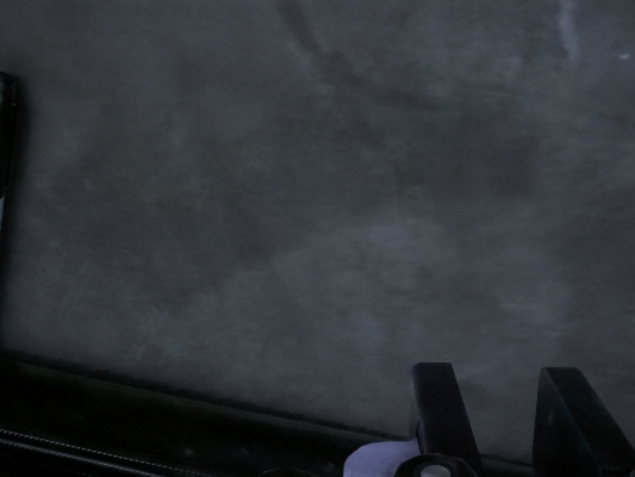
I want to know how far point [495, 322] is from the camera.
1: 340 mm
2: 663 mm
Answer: 1
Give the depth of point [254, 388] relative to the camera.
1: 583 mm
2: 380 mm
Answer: 2
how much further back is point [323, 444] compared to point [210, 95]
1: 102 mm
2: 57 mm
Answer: 2
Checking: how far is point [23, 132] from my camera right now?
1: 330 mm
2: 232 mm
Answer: 1
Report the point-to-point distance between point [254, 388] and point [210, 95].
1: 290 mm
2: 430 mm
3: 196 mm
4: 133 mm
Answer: 4
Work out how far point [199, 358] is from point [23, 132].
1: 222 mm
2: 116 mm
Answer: 2
